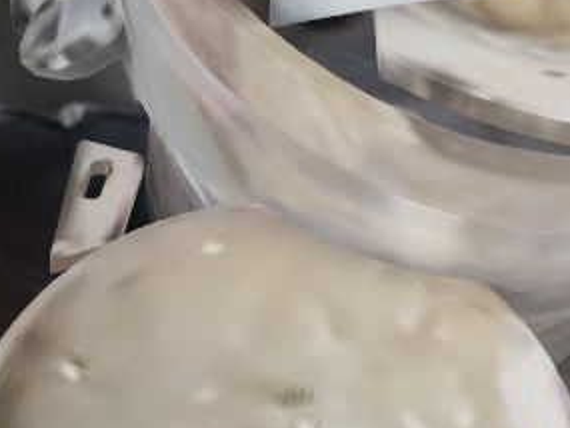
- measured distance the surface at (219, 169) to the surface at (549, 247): 6 cm
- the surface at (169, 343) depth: 26 cm
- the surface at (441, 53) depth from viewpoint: 26 cm
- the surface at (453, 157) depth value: 23 cm
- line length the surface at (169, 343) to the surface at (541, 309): 7 cm
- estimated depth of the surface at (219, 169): 28 cm
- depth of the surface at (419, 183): 24 cm
